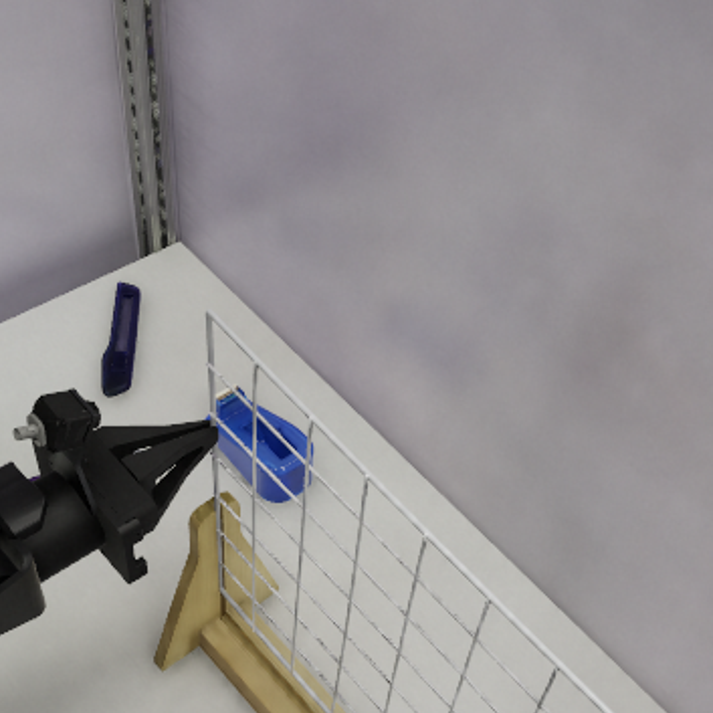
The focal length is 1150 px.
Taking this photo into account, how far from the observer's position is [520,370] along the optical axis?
929mm

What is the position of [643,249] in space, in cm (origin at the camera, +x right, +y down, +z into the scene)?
(19.2, -7.2, 75.3)

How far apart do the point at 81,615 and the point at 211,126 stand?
47.3 cm

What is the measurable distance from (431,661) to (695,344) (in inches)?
16.34

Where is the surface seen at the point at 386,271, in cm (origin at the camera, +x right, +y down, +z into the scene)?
(2.8, -7.4, 102.0)

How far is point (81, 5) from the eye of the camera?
1092 mm

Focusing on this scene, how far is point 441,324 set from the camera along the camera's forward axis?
99.0 centimetres

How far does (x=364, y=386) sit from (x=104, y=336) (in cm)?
28.1

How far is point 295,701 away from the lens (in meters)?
0.95

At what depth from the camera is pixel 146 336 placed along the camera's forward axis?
1237 mm

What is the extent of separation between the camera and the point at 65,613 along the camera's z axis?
1025 millimetres

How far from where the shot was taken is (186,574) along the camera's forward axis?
0.92 metres

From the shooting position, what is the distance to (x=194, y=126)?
117.6 centimetres
